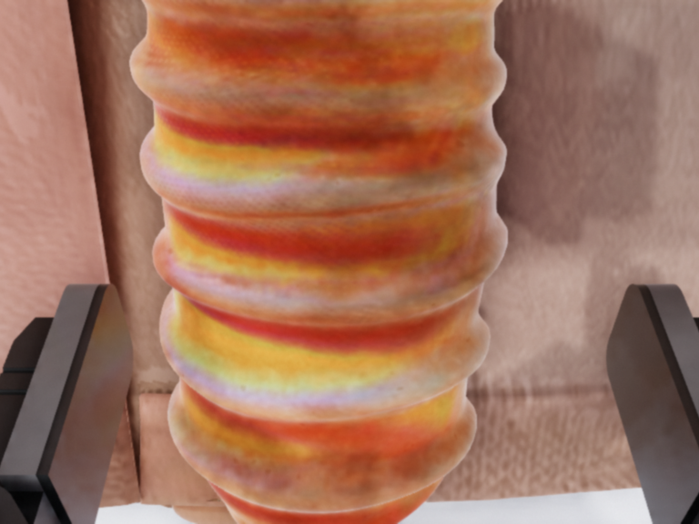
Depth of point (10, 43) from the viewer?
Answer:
around 142 mm
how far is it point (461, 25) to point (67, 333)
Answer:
around 75 mm
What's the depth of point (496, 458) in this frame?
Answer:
around 177 mm
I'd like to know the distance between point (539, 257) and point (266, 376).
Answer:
around 63 mm
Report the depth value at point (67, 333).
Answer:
around 118 mm
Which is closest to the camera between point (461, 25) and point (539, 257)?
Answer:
point (461, 25)
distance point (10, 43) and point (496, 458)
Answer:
around 131 mm
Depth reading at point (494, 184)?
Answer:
around 137 mm
